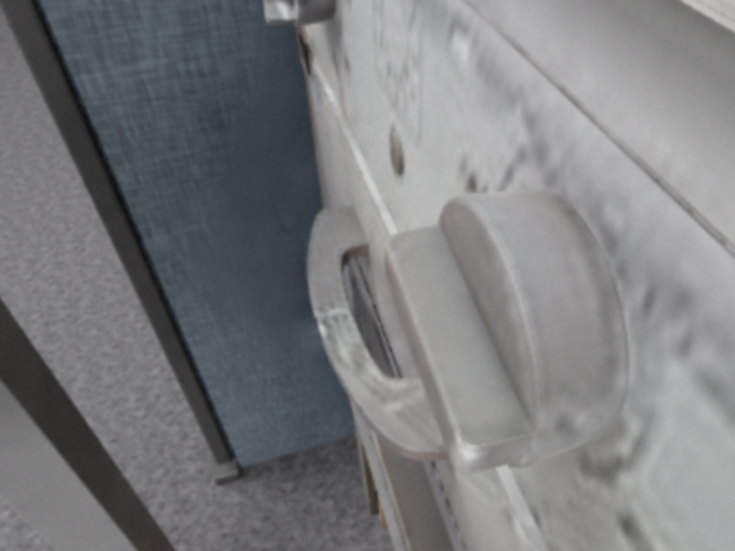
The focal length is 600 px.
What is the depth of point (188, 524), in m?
0.664
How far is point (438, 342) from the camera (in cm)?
8.5
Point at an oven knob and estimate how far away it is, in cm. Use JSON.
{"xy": [542, 289], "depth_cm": 7.3}
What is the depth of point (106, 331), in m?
0.856
